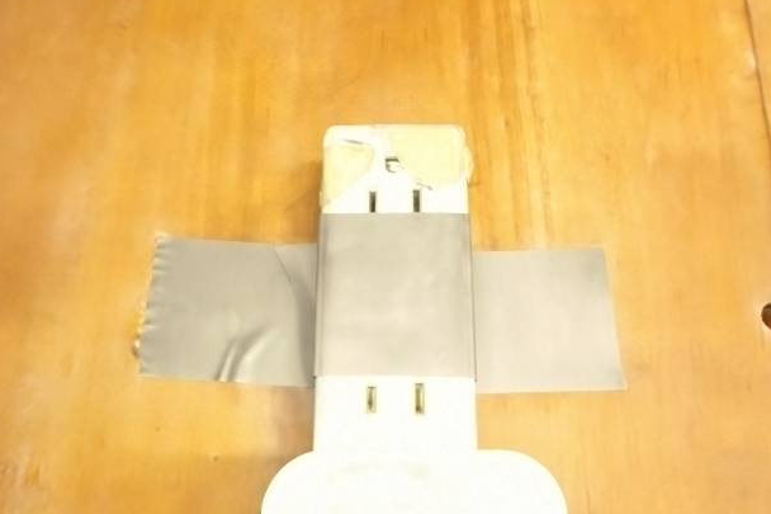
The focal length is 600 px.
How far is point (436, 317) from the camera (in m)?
0.162
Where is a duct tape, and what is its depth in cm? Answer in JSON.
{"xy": [417, 311], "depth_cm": 16.2}
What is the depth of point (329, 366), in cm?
15.8
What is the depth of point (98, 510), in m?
0.174
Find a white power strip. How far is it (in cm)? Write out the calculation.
Location: (360, 160)
Edge pixels: (322, 168), (472, 168)
Apparent span = 472 - 322 = 150 px
True span: about 4.4 cm
Depth = focal length * true span / apparent span = 600 * 4.4 / 150 = 17.6 cm
